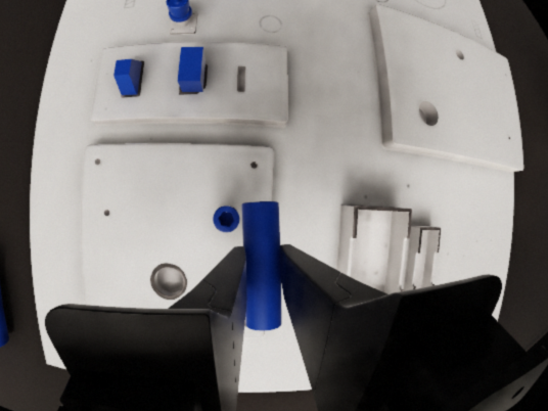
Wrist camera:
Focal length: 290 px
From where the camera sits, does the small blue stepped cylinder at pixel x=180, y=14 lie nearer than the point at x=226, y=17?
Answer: Yes.
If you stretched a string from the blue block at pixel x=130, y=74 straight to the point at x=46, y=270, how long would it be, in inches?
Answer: Approximately 5 inches.
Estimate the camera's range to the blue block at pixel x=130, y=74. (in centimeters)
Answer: Roughly 13 centimeters.
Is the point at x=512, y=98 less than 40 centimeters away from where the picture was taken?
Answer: Yes.
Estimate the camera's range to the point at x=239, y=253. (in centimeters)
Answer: About 10 centimeters.
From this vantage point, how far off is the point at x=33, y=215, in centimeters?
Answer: Maybe 14 centimeters.
